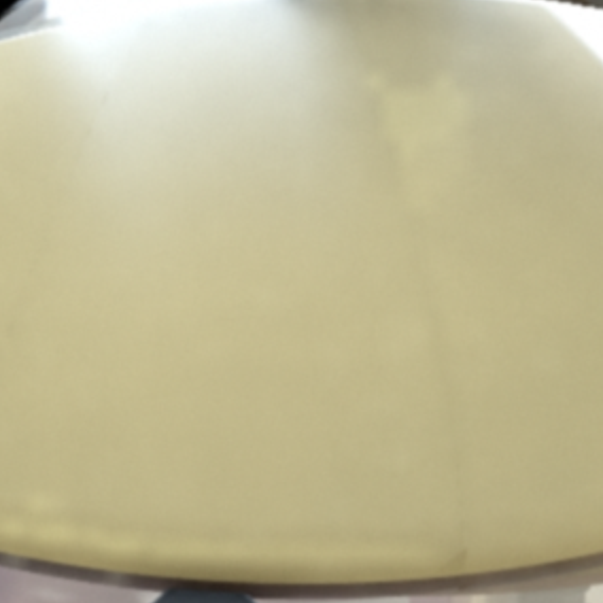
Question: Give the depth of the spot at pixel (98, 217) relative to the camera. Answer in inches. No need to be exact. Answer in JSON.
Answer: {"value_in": 4}

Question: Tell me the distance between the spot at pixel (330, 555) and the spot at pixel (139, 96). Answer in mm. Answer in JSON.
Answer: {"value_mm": 133}

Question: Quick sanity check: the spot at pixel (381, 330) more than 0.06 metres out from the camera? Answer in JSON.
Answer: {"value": true}

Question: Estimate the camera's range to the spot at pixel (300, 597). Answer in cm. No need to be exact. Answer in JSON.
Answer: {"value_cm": 7}

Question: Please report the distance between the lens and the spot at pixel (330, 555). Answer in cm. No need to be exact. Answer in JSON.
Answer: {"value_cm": 7}

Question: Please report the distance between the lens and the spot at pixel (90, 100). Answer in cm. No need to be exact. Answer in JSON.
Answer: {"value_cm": 14}

